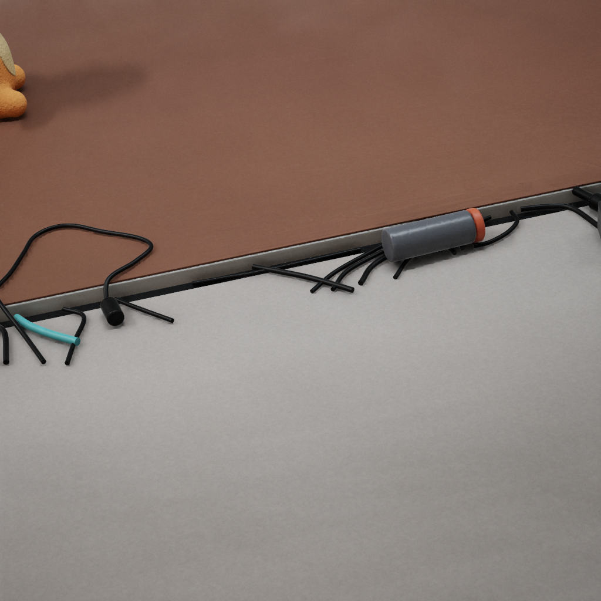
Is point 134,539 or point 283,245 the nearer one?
point 134,539

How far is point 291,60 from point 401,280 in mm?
544

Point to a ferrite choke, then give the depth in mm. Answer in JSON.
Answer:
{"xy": [111, 310], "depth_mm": 971}

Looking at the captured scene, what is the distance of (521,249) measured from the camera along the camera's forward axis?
40.00 inches

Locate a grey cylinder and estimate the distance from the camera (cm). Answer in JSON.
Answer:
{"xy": [446, 226], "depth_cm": 100.6}

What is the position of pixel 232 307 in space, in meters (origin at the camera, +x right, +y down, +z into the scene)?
(-0.059, 0.006, 0.985)

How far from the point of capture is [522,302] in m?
0.944

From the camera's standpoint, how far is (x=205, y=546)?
742 millimetres

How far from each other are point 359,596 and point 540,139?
0.631m

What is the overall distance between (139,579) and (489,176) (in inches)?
22.53

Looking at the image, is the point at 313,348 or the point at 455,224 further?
the point at 455,224

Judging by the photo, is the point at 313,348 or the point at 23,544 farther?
the point at 313,348

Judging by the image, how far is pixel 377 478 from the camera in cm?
77.9

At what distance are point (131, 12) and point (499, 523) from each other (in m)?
1.173

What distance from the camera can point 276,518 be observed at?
75.7 centimetres

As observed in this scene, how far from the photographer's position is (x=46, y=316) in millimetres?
1012

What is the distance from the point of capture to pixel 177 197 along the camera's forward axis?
1.147 m

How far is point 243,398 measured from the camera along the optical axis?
0.873 m

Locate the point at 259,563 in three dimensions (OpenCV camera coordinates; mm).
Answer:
(-27, 169, 724)
